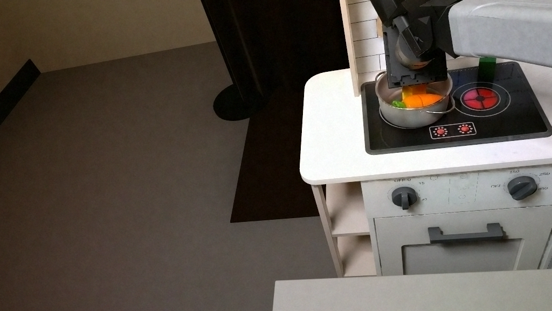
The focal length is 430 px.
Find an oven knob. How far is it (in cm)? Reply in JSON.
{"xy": [523, 188], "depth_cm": 65.1}
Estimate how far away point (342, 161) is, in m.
0.702
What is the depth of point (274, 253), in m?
1.267
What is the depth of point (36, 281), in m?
1.419
